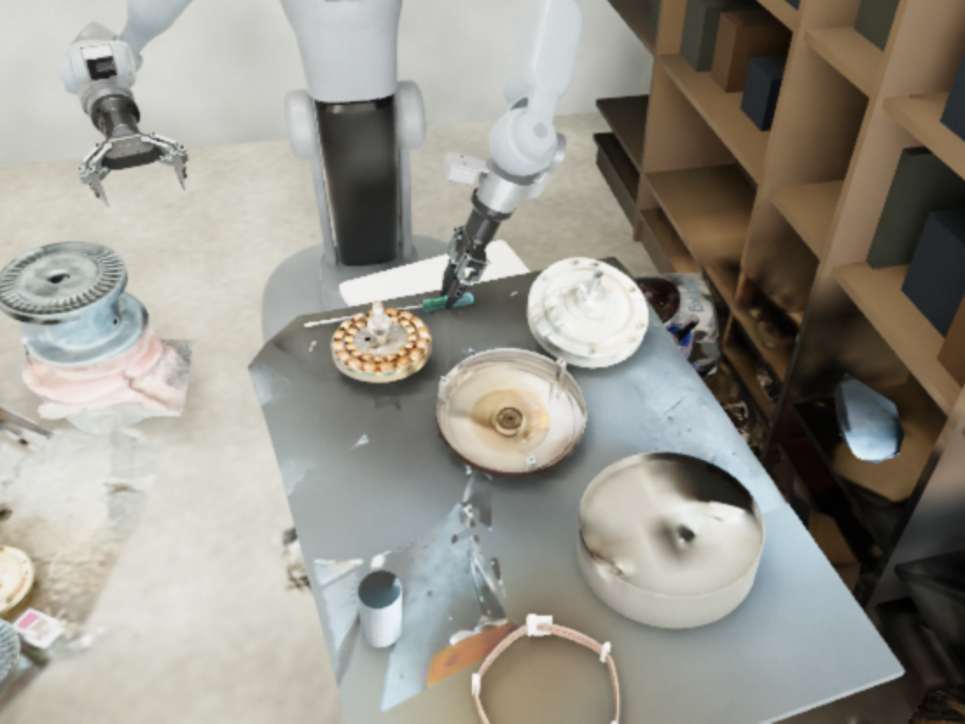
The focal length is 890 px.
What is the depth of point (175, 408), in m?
2.077
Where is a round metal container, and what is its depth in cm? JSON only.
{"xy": [633, 549], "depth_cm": 104.0}
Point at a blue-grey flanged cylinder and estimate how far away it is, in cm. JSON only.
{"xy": [109, 273], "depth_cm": 207.2}
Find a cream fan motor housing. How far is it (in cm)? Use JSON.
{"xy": [591, 333], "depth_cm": 131.7}
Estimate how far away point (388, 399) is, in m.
1.281
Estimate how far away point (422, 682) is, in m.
0.958
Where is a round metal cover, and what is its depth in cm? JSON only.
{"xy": [476, 418], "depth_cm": 123.5}
